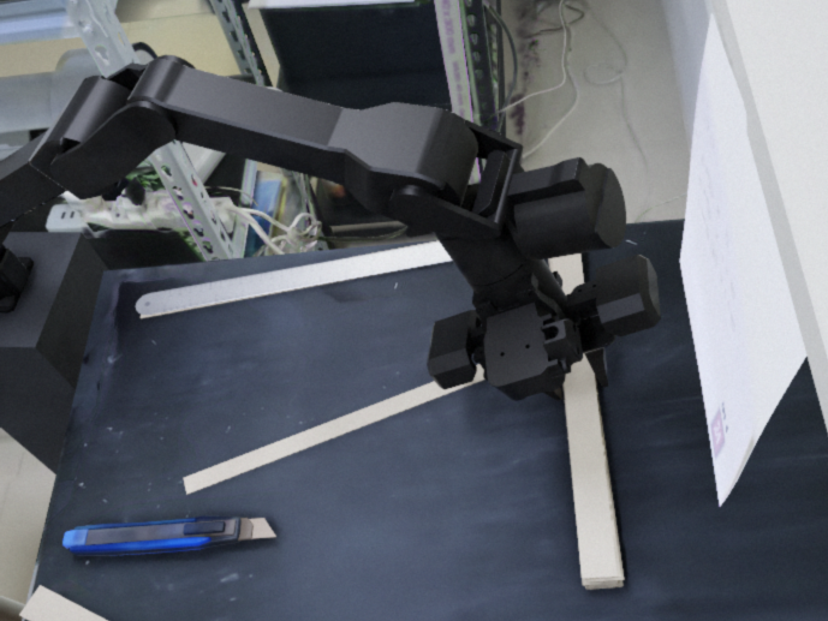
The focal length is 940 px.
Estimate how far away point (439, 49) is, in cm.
168.0
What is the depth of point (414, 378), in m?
0.829
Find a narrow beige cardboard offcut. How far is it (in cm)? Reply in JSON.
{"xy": [333, 430], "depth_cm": 80.7}
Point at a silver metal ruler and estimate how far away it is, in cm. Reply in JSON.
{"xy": [386, 261], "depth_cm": 90.1}
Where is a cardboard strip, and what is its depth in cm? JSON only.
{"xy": [595, 503], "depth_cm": 72.5}
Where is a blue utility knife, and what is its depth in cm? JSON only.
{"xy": [112, 545], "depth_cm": 75.3}
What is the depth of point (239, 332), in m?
0.879
